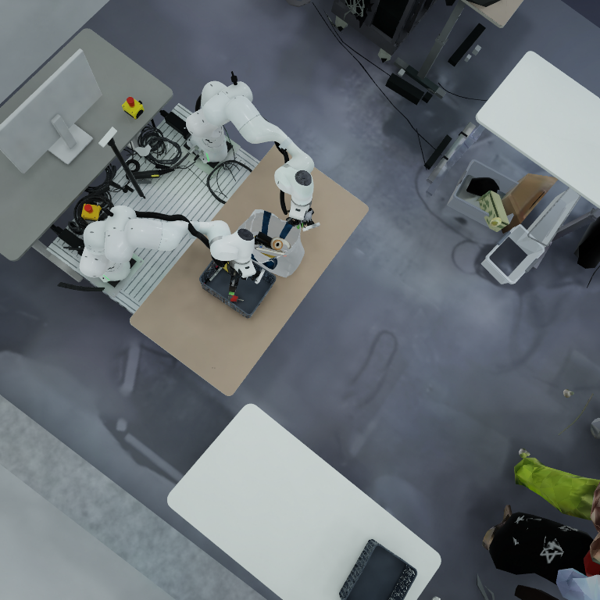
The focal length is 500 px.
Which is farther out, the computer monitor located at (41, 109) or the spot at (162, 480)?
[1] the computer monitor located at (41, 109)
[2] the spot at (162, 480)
2

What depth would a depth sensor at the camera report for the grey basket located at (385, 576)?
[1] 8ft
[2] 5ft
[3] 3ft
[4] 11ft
1

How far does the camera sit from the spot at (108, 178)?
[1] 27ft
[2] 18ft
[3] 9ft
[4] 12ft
3

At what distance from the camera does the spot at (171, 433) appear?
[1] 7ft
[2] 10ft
2

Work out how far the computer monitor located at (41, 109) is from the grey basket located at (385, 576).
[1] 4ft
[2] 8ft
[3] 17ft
2

